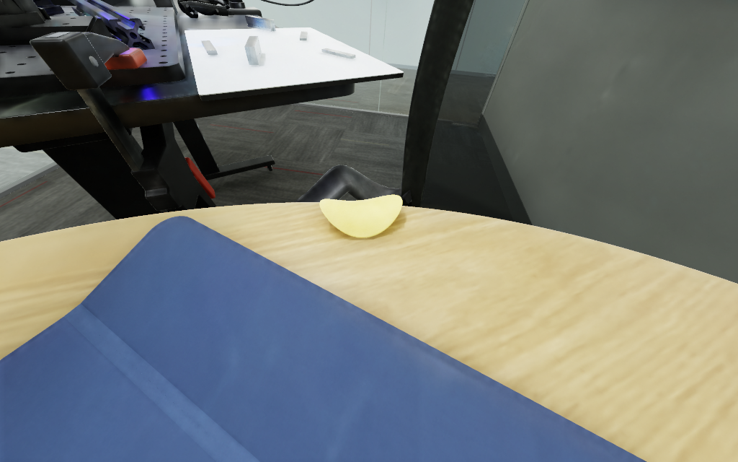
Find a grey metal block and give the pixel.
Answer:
(253,55)

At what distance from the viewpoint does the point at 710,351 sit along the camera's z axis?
0.355 ft

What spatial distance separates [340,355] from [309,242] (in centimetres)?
7.1

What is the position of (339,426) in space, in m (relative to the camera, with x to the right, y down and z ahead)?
(-0.009, 0.063, 0.076)

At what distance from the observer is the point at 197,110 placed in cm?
21.2

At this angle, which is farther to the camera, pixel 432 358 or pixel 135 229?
pixel 135 229

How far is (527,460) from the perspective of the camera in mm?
67

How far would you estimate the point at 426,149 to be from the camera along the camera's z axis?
26.3cm

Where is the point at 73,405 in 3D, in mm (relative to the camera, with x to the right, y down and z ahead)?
(-104, 61, 82)

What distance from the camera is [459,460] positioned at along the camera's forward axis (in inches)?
2.71

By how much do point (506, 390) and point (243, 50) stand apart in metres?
0.410

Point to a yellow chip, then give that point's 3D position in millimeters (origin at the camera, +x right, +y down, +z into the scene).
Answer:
(367, 216), at (-1, -9, 148)

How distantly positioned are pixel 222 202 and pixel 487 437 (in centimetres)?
139.7

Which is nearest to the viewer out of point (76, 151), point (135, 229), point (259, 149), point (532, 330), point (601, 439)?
point (601, 439)

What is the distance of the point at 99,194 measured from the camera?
1.048 feet

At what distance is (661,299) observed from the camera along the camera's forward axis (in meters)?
0.125

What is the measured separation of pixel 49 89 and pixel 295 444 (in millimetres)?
321

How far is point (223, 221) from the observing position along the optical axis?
0.148 m

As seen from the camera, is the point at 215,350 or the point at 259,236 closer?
the point at 215,350
